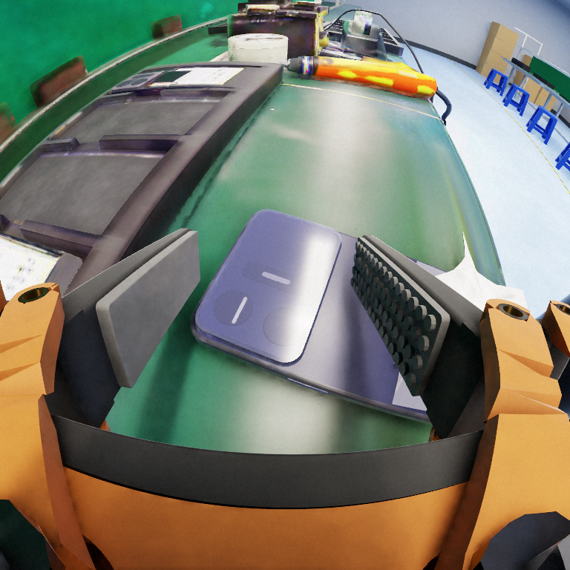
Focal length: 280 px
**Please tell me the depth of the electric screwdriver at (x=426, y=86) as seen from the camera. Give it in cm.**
It's about 27.6cm away.

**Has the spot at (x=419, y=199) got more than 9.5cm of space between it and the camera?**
yes

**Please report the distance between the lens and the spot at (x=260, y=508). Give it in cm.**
Around 1.6cm.

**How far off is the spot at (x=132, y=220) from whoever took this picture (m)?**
Somewhere near 0.122m.

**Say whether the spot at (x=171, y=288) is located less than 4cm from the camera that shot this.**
no

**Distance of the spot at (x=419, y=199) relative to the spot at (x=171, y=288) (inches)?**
roughly 6.8in

